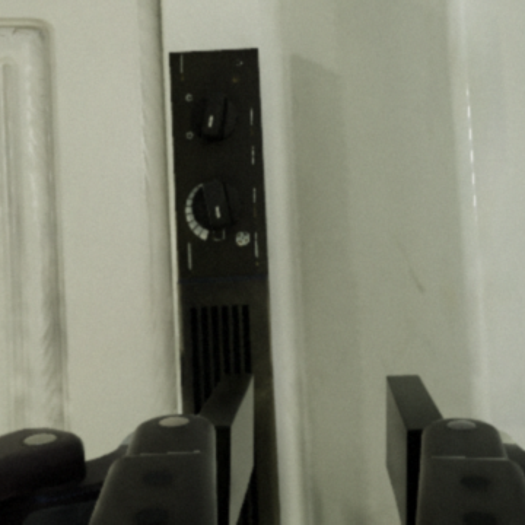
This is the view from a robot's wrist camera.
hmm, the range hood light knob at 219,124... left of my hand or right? Left
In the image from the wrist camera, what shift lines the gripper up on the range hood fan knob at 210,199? 0.061 meters left and 0.057 meters up
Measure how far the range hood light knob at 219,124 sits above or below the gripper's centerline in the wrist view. 0.098 meters up
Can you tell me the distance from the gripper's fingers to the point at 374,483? 0.168 meters
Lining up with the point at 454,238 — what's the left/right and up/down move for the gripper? 0.050 meters right and 0.039 meters up
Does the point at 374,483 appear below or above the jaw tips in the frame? Below
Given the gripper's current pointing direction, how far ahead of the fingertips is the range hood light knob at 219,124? 0.226 meters
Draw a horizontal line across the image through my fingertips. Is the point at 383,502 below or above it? Below
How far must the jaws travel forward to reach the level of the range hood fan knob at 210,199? 0.219 meters
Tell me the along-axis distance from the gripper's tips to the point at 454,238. 0.102 meters
